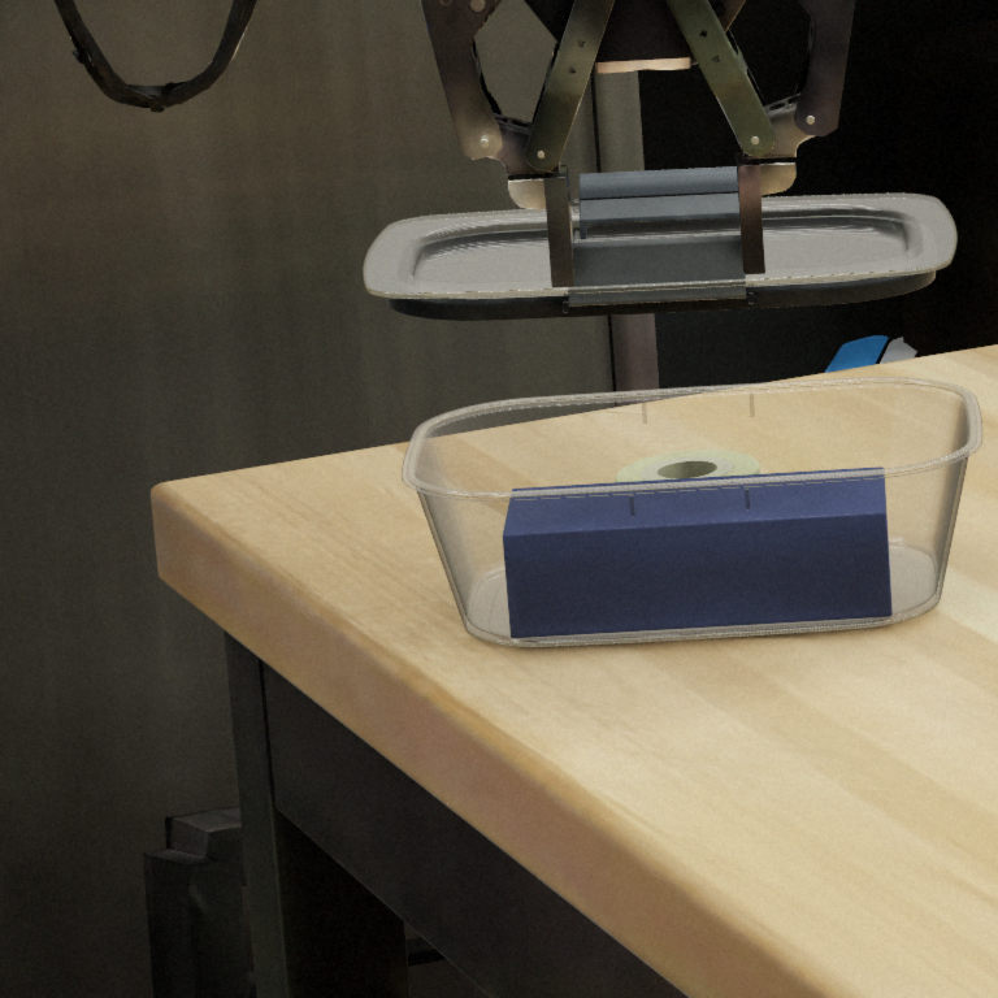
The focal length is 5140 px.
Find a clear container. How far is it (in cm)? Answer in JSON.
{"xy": [489, 550], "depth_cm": 170.5}
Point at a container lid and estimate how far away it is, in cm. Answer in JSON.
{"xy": [641, 229], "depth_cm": 177.5}
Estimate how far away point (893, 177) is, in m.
2.728
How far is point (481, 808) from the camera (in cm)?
164.8
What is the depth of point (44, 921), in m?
2.234
